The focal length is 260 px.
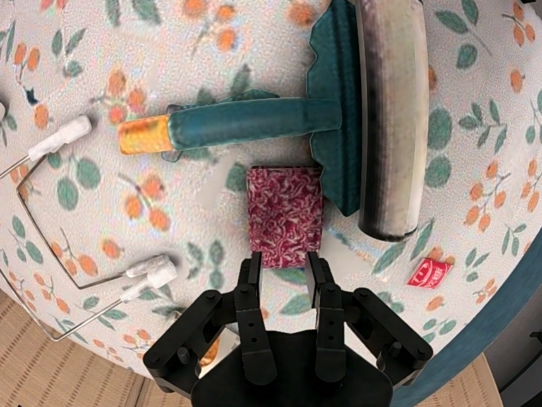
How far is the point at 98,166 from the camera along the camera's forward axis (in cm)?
18.8

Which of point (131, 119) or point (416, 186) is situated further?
point (131, 119)

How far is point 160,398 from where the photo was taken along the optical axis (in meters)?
0.514

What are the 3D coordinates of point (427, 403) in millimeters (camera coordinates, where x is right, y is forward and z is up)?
(459, 493, -588)

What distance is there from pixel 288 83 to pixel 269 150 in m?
0.051

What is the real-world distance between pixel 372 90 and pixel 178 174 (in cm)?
15.2

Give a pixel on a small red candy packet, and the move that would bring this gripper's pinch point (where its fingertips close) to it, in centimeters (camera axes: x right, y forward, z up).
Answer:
(436, 275), offset (16.5, 4.9, -3.2)

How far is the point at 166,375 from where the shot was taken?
90mm

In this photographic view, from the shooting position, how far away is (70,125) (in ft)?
0.492

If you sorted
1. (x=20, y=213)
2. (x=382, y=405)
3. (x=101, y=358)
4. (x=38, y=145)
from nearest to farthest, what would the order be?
(x=382, y=405), (x=38, y=145), (x=20, y=213), (x=101, y=358)

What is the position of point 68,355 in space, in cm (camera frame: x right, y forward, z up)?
(-51.6, 43.1, -38.6)

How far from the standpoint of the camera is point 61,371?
38.4cm

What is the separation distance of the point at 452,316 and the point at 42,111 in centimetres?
53.7

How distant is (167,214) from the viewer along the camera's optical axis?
8.12 inches

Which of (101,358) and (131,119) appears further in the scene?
(101,358)

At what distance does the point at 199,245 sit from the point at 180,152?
0.278 feet

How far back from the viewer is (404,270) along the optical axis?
0.233 meters

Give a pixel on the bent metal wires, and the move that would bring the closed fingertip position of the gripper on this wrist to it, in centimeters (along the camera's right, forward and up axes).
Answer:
(157, 278), offset (-10.7, 2.5, -2.0)

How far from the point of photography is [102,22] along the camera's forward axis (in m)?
0.141
